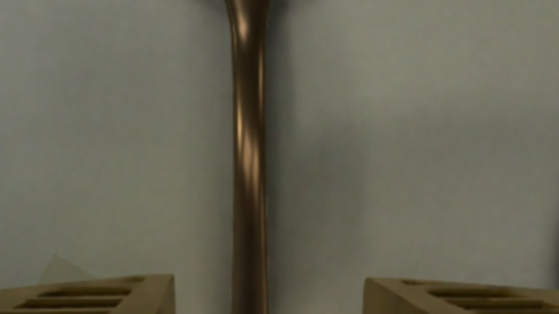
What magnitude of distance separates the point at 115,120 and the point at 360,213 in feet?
0.172

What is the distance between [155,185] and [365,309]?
2.26 inches

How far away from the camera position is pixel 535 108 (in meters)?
0.174

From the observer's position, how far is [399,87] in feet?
0.562

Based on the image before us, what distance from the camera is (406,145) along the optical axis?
173mm

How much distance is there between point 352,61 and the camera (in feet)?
0.558

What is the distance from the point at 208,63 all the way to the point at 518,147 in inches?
2.52

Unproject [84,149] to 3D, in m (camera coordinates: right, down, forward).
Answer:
(-0.039, -0.001, 0.169)

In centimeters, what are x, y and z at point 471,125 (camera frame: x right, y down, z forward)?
(3.8, -0.6, 17.3)

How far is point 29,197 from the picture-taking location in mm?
170

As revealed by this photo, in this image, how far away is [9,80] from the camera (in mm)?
166

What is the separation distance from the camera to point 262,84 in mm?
158

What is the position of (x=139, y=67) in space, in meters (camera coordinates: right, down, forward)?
(-0.028, -0.018, 0.168)

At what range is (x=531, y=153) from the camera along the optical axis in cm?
17.5

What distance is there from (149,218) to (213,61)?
0.112 ft

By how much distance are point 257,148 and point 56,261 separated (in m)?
0.048

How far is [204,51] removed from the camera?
16.8 centimetres
